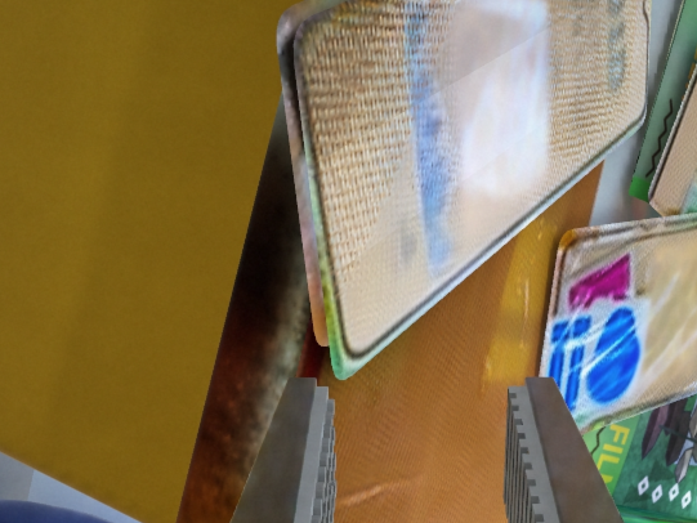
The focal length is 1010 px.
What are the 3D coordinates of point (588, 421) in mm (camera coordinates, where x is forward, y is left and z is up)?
(342, -82, -55)

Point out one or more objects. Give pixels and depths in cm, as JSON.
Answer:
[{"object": "beige rectangular slab", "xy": [410, 141], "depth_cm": 21.8}]

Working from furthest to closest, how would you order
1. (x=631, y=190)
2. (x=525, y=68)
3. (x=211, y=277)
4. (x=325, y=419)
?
(x=211, y=277) > (x=631, y=190) > (x=525, y=68) > (x=325, y=419)

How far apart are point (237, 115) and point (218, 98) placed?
0.040 feet

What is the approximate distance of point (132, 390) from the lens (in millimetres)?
396

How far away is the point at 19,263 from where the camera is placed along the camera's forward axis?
0.440 m

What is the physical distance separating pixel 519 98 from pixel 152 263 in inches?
7.47

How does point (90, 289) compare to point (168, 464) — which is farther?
point (90, 289)

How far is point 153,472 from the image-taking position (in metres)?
0.387

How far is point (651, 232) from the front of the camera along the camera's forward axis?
1.105 ft

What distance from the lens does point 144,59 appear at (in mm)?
408

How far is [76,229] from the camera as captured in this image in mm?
422

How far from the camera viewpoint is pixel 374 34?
7.83 inches

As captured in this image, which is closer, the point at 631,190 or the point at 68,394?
the point at 631,190

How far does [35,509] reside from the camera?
1.165 meters

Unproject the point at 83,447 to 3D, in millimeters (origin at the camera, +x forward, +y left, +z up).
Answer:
(409, 106, -74)

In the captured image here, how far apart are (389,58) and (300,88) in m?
0.028

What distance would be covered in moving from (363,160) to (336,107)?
15 millimetres
